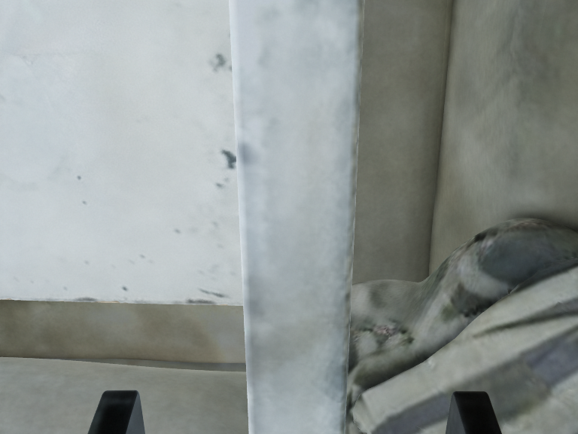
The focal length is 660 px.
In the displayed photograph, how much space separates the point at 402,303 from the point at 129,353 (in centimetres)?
41.8

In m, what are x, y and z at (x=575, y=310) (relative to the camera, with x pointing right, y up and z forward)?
(0.178, -0.058, 0.414)

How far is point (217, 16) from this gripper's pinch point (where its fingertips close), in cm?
24.1

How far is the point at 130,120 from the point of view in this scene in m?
0.367

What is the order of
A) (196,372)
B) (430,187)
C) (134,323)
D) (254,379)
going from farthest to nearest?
1. (134,323)
2. (430,187)
3. (196,372)
4. (254,379)

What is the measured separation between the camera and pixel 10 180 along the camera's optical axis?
0.388 meters

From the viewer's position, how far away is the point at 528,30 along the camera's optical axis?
441 mm

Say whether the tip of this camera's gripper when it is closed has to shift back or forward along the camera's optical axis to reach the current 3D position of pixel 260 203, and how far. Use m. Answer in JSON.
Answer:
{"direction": "back", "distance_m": 0.027}

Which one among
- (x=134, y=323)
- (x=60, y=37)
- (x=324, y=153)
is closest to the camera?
(x=324, y=153)

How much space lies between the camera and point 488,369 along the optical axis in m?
0.440

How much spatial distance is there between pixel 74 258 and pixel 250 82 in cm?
33.1

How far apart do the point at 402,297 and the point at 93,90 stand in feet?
0.994

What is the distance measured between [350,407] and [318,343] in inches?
15.03

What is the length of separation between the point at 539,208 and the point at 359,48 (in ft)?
1.339

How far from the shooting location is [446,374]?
1.496 ft

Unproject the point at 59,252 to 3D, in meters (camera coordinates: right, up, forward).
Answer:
(-0.142, -0.022, 0.410)

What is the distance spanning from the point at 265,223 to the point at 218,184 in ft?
0.866

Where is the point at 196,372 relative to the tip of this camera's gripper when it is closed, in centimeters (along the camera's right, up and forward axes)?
(-8.3, -9.8, 44.7)

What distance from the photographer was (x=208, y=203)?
1.274 feet

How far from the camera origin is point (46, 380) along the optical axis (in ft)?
1.722

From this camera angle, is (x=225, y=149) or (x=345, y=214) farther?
(x=225, y=149)

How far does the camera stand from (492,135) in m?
0.522

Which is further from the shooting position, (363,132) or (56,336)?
(56,336)

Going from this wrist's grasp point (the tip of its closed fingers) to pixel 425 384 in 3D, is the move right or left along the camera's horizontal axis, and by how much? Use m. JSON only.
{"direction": "right", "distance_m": 0.094}

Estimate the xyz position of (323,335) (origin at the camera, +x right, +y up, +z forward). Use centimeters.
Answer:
(0.7, -2.4, 13.3)

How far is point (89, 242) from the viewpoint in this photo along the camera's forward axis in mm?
405

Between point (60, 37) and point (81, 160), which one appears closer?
point (60, 37)
